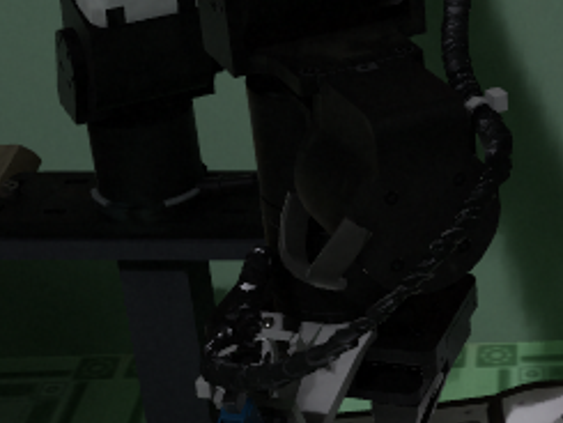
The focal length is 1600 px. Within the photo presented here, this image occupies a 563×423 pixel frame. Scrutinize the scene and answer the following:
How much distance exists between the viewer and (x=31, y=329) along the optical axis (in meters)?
1.416

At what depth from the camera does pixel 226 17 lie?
1.936 ft

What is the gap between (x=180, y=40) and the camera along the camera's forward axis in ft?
2.910

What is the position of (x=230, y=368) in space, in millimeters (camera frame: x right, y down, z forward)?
(-17, 54, 558)

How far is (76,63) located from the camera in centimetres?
89.1

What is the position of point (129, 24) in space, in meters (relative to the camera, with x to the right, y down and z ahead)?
(-0.080, -0.100, 0.871)

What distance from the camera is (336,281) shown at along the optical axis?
565mm

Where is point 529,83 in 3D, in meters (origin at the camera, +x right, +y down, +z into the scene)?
(0.194, -0.101, 1.245)

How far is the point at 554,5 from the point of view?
121.2cm

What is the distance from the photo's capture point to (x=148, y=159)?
93.6cm

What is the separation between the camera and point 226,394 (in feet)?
1.916

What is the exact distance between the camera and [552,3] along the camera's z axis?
3.974ft
